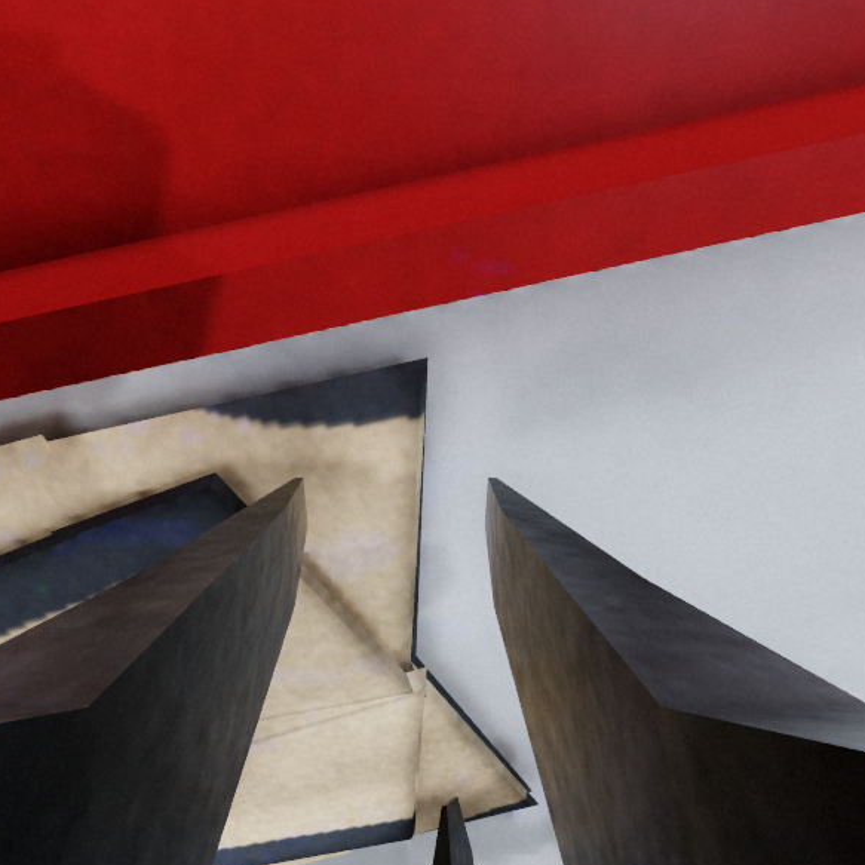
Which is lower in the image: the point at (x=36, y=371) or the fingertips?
The fingertips are lower in the image.
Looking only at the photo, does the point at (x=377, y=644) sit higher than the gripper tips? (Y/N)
N.
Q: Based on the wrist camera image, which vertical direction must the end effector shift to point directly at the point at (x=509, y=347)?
Up in the wrist-cam view.
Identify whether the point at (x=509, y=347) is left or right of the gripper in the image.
Right, as far as I can tell.
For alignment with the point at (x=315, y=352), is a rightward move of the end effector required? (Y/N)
N
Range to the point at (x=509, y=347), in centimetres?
Estimated at 10.6 cm.
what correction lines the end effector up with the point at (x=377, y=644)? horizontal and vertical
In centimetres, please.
The move is 0.5 cm to the left and 4.2 cm down.
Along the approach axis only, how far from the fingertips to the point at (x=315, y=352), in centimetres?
Roughly 1.4 cm.
